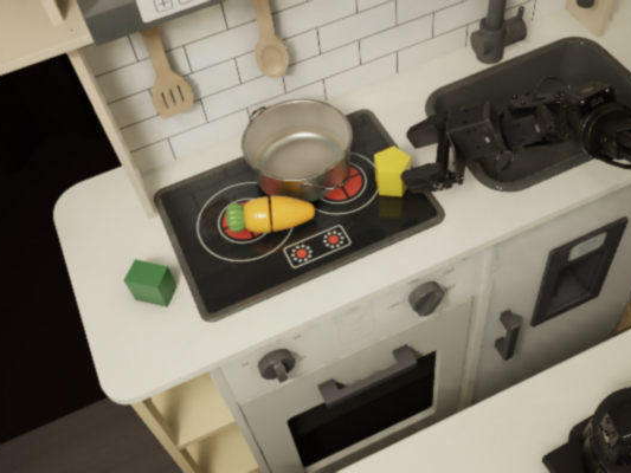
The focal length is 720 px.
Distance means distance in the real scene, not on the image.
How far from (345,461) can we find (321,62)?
59.6 centimetres

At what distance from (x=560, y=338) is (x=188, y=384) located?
1.831ft

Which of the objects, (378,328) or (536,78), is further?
(536,78)

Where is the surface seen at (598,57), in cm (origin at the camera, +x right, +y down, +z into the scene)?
(34.8, -22.1, 88.5)

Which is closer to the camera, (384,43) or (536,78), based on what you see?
(384,43)

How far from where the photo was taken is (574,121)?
2.020ft

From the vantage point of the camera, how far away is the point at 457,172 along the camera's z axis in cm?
70.0

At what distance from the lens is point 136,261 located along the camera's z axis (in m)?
0.726

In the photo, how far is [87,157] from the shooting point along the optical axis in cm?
164.6

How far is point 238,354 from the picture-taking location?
0.702 meters

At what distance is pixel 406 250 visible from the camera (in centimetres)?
74.6

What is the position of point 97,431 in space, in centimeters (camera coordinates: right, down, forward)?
(-37.9, 33.9, 126.0)

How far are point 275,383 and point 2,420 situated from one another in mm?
717

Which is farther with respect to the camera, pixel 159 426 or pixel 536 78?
pixel 536 78

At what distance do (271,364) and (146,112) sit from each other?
1.000 feet

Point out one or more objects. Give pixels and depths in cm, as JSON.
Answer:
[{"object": "toy carrot", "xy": [289, 216], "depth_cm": 75.0}, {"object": "wooden spoon", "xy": [275, 65], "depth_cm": 78.4}, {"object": "oven knob", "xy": [424, 302], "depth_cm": 78.0}, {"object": "yellow block", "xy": [385, 179], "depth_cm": 76.4}, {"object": "green block", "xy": [154, 282], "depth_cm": 71.0}, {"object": "pot", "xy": [306, 162], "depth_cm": 82.6}]

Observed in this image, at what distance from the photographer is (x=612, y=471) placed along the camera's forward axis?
628 millimetres

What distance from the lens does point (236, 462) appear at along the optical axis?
3.271 feet
